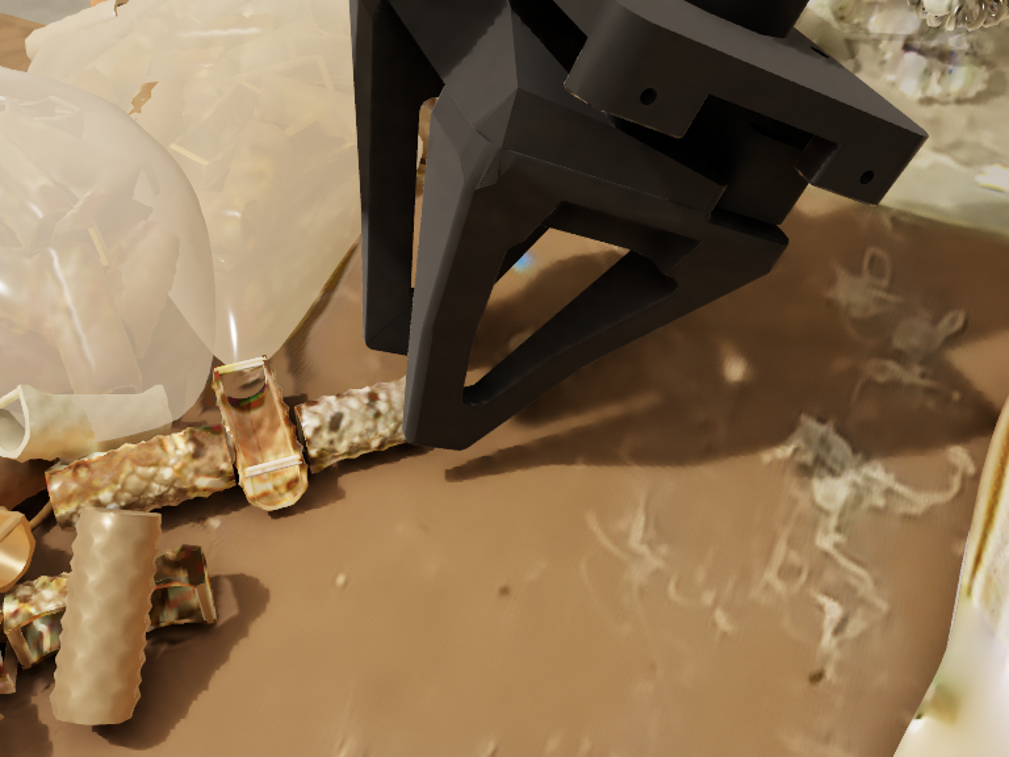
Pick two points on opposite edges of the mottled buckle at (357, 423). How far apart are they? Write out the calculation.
Actual span: about 1.4 cm
Edges: (346, 390), (367, 452)
Span in the image = sqrt((367 - 346)^2 + (452 - 390)^2) = 65 px
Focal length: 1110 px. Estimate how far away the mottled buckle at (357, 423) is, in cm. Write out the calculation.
Depth = focal length * actual span / span in the image = 1110 * 1.4 / 65 = 23.9 cm
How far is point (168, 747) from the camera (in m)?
0.193
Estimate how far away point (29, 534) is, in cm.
19.6
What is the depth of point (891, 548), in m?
0.225
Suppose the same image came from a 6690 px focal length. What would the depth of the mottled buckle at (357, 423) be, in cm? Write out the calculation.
Depth = focal length * actual span / span in the image = 6690 * 1.4 / 65 = 144.1 cm
